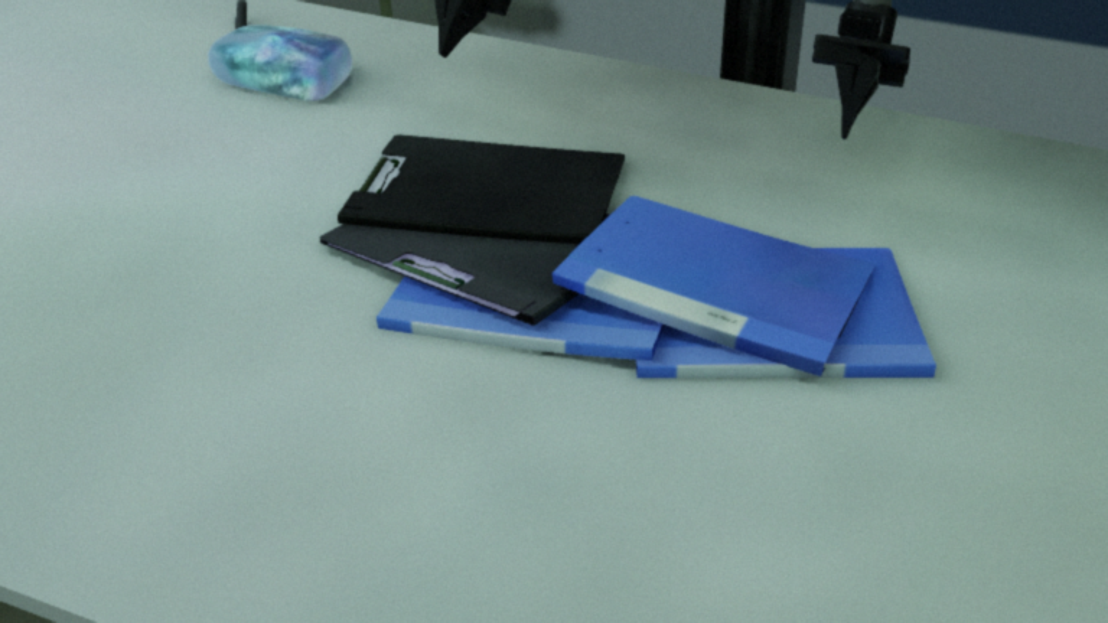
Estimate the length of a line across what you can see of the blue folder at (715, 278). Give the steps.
True size ≈ 30.6 cm
Edges: (587, 237), (847, 320)
Apparent size = sqrt((847 - 587)^2 + (320 - 237)^2) = 273 px
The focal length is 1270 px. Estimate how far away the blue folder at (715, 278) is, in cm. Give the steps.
Depth = focal length * true size / apparent size = 1270 * 30.6 / 273 = 142.4 cm
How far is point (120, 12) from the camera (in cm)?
207.1
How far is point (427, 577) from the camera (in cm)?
112.3
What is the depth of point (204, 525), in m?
1.176
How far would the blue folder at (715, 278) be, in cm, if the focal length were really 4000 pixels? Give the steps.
Depth = focal length * true size / apparent size = 4000 * 30.6 / 273 = 448.4 cm
